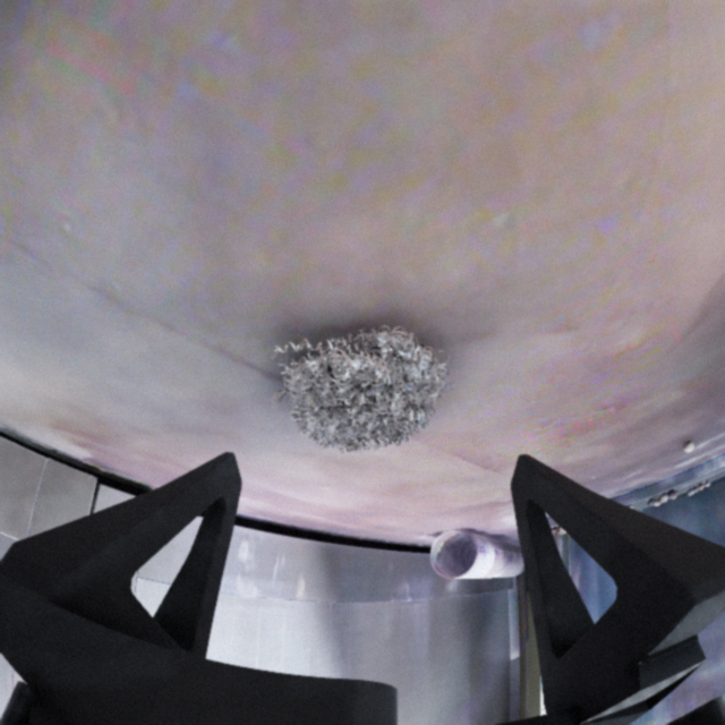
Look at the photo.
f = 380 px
- the pipe seen at x=504, y=559 / pixel x=228, y=518 distance: 0.488 m
- pixel x=190, y=595 camera distance: 0.083 m
- pixel x=562, y=623 depth from viewpoint: 0.074 m
- the pipe seen at x=504, y=559 distance from lens: 0.459 m
- range to pixel x=437, y=555: 0.422 m
- pixel x=228, y=518 range from camera: 0.104 m
- camera-to-pixel x=463, y=683 distance: 0.449 m
